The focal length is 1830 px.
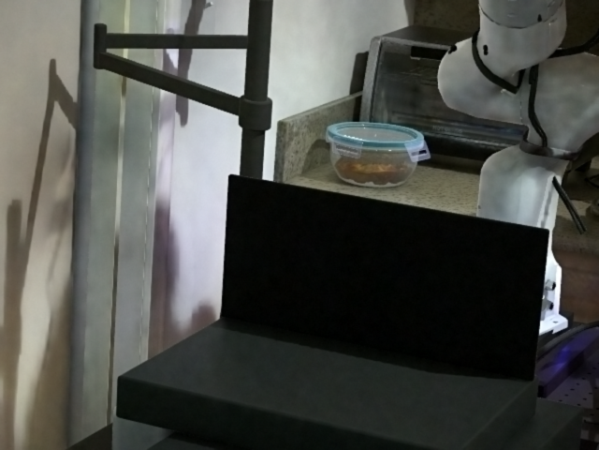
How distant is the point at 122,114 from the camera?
8.710ft

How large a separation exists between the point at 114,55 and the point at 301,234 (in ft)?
1.691

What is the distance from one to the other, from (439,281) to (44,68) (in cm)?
75.6

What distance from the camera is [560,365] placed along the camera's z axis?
2477mm

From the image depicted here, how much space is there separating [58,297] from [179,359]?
67.2cm

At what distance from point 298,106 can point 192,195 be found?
14.99 inches

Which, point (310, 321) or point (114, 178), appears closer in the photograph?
point (310, 321)

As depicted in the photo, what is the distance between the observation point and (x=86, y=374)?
2.768 metres

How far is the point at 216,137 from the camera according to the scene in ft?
9.306

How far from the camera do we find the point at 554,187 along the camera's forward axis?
99.21 inches

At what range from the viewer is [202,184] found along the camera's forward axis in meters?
2.819

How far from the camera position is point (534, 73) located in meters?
2.424

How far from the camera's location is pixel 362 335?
217.3 centimetres

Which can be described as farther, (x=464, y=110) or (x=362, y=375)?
(x=464, y=110)

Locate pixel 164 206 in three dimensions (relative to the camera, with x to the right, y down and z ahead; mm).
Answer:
(-199, -27, 2697)

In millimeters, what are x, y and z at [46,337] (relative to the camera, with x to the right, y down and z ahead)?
(-375, 167, 2713)

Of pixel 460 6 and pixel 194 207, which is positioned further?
pixel 460 6
